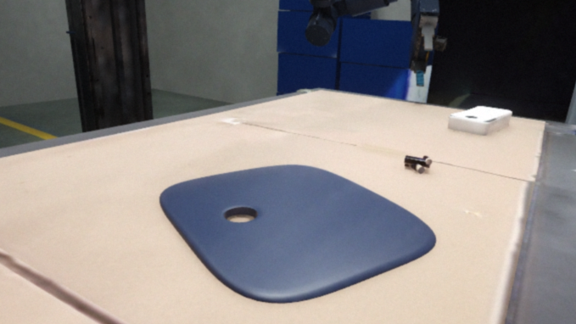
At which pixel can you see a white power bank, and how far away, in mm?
(481, 116), 749 mm

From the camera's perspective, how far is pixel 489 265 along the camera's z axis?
0.318 meters

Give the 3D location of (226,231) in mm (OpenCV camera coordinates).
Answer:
(-51, 57, 337)

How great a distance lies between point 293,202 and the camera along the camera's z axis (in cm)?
39.2

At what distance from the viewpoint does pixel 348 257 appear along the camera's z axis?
310 mm

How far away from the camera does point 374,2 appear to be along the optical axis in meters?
1.136

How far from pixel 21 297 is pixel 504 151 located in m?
0.634

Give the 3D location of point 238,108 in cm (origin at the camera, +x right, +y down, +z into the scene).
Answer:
(-10.1, -10.9, 85.2)

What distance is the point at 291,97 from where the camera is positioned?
3.296ft

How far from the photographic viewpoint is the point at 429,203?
16.96 inches

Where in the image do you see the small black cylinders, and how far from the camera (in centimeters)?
(412,160), 52.7 centimeters

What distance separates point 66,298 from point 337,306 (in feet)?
0.560

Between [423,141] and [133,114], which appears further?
[133,114]

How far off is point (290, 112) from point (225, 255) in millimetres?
566

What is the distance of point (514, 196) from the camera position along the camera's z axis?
1.503 feet

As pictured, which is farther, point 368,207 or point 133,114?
point 133,114

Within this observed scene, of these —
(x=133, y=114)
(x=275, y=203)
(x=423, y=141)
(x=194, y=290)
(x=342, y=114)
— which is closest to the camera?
(x=194, y=290)

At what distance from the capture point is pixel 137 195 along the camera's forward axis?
16.59 inches

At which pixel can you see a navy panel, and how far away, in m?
[369,237], 0.337 m

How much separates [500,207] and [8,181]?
1.714 feet
